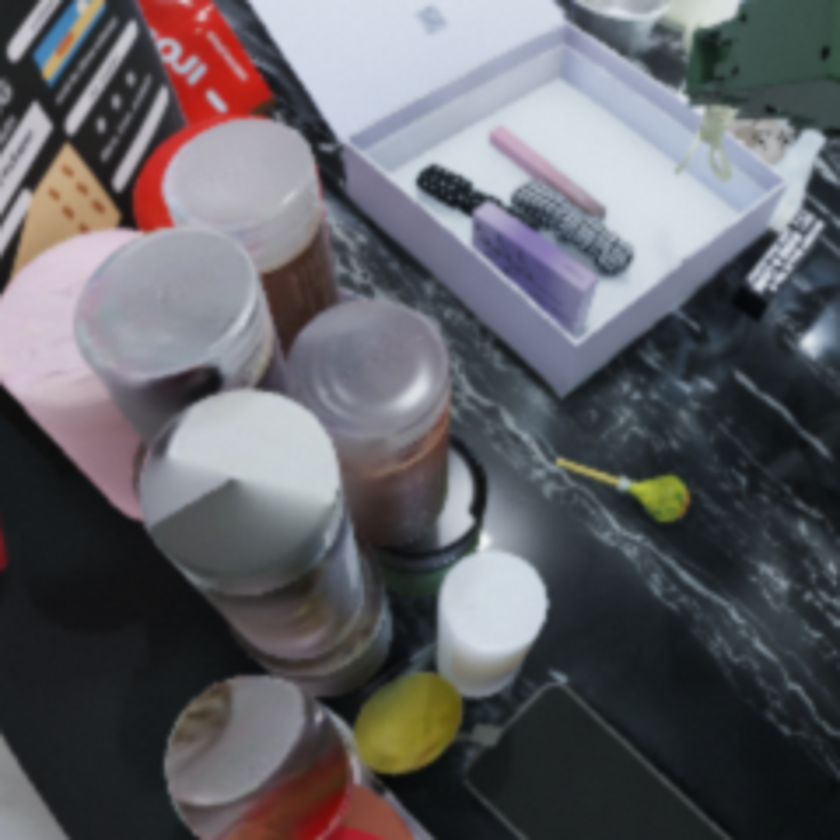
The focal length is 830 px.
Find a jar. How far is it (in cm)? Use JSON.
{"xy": [197, 337], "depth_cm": 24.9}
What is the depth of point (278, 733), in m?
0.34
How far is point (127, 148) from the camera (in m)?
0.43
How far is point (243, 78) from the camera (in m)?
0.53
